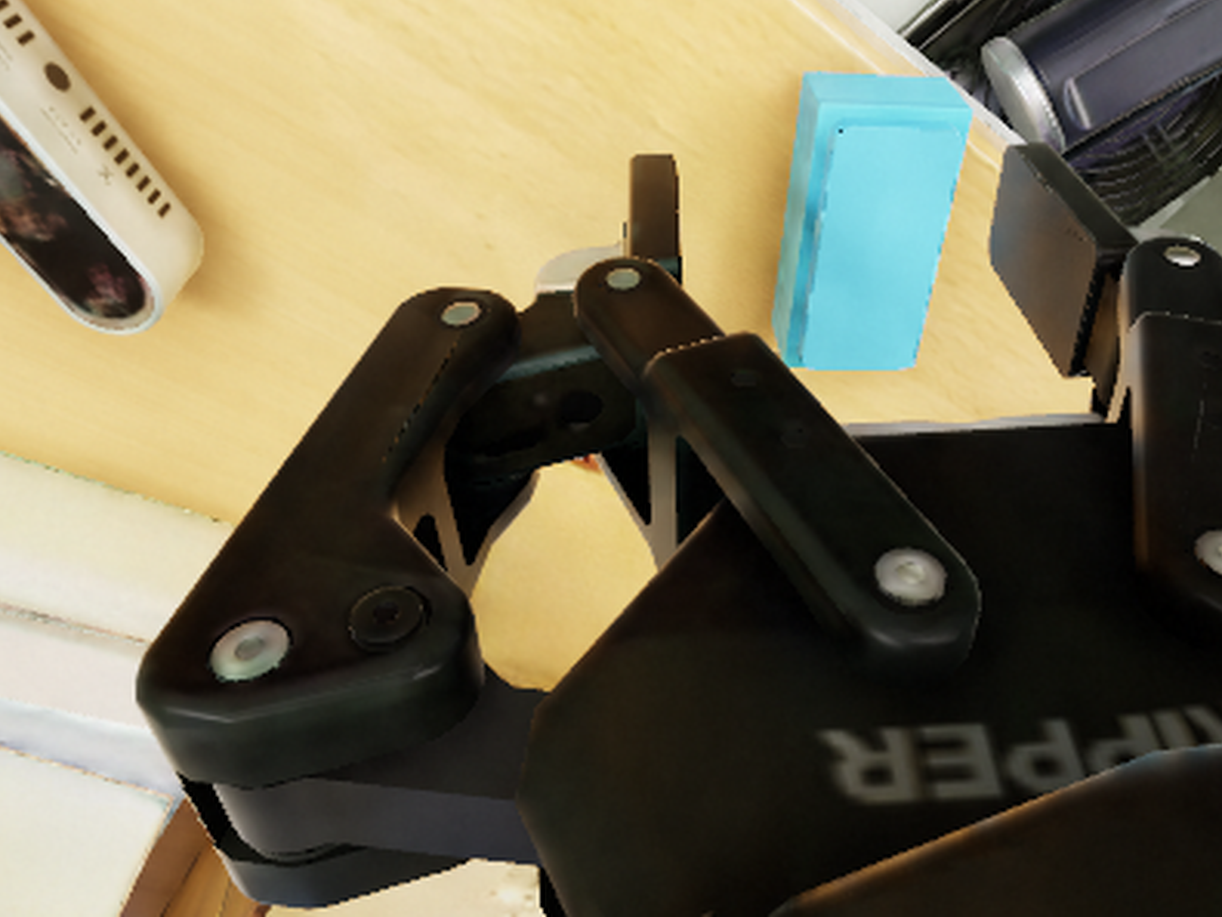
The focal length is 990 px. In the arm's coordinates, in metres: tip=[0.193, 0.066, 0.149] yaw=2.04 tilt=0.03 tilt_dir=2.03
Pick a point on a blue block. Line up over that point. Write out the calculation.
Blue block: at (825, 291)
Where the gripper would land: (781, 80)
Error right in the image ≈ 0.007 m
Error up in the image ≈ -0.039 m
Image right, in the arm's axes = (cos(yaw), sin(yaw)) = (cos(2.04), sin(2.04)) = (-0.452, 0.892)
Image up, in the arm's axes = (-sin(yaw), cos(yaw)) = (-0.892, -0.452)
Move = error right · image right + error up · image up = 0.007 · (-0.452, 0.892) + (-0.039) · (-0.892, -0.452) = (0.032, 0.024) m
Target = tip + move = (0.193, 0.066) + (0.032, 0.024) = (0.225, 0.090) m
Length of the move = √(0.032² + 0.024²) = 0.040 m
Already lined up (within 0.02 m)? 0.040 ≥ 0.02, so no
